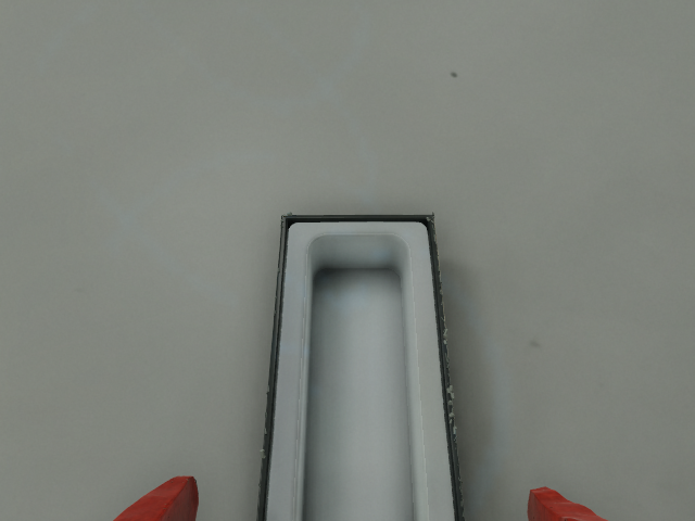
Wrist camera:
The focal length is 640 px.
depth to the point at [503, 279] (millimeters): 208
depth to the open box @ [340, 334] (millimeters): 192
depth to the point at [363, 355] (millimeters): 188
depth to the point at [516, 195] (millimeters): 229
depth to the point at [98, 130] (millimeters): 245
depth to the point at [241, 259] (millimeters): 212
